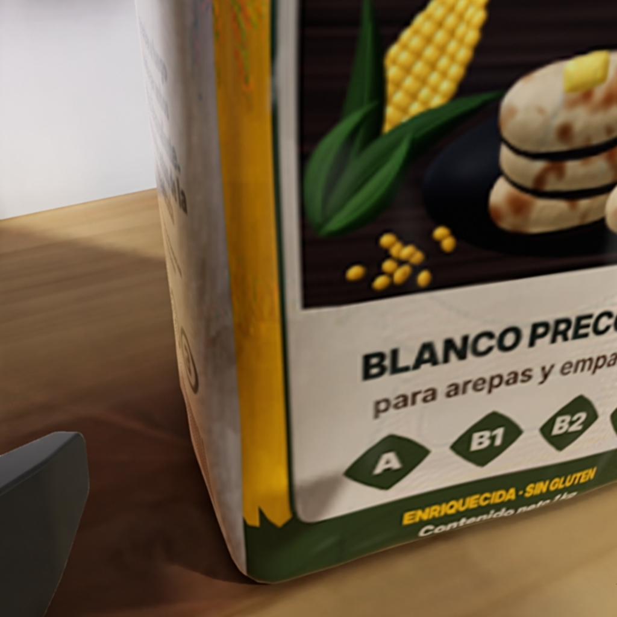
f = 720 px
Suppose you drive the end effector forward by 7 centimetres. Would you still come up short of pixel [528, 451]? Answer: no
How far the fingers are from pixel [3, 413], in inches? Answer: 5.1 inches
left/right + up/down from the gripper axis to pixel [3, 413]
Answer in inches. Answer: left 3.8 inches, down 1.2 inches
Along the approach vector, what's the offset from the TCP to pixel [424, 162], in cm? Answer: 0.6 centimetres
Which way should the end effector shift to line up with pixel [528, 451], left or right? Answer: right
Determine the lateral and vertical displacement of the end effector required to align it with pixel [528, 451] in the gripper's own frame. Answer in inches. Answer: right 1.4 inches, down 0.7 inches
